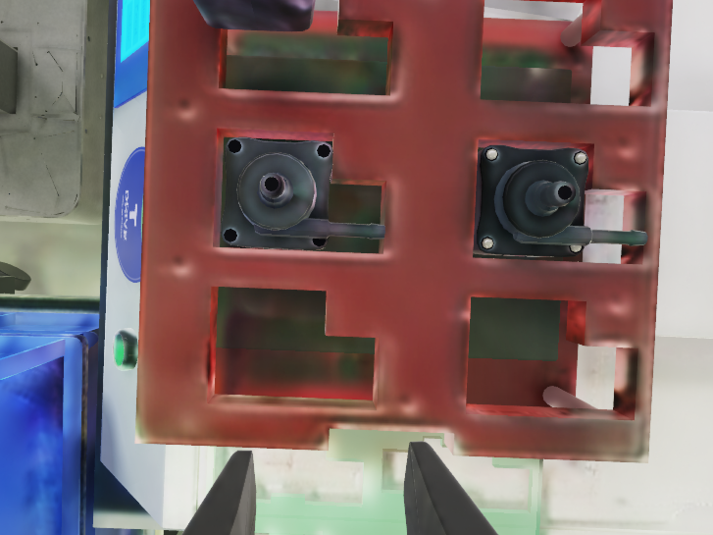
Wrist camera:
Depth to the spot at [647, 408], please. 217 millimeters.
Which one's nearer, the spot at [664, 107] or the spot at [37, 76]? The spot at [664, 107].
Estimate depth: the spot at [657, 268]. 216 millimeters.
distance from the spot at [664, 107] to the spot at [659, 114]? 3 millimeters.
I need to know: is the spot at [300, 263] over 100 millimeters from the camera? Yep.
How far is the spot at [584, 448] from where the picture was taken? 215 millimeters.
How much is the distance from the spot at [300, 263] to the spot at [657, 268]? 139 millimeters.
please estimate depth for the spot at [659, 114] 215 millimeters.
